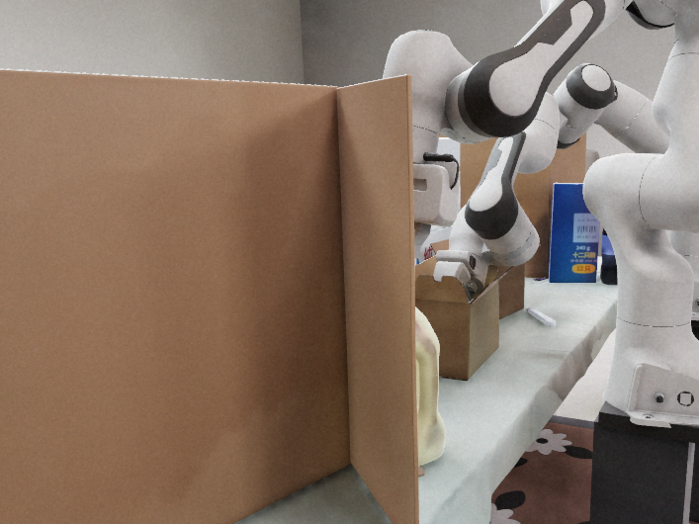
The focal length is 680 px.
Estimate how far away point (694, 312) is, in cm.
156.5
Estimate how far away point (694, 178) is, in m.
0.920
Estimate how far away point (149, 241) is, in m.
0.659
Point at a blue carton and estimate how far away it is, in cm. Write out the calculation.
Position in the image: (574, 228)
Edges: (572, 282), (577, 182)
Size in the image = sqrt((577 - 572)^2 + (282 - 182)^2) = 100 px
Actual size ≈ 28.9 cm
Depth = focal length * actual size / size in the image = 680 * 28.9 / 100 = 196.5 cm
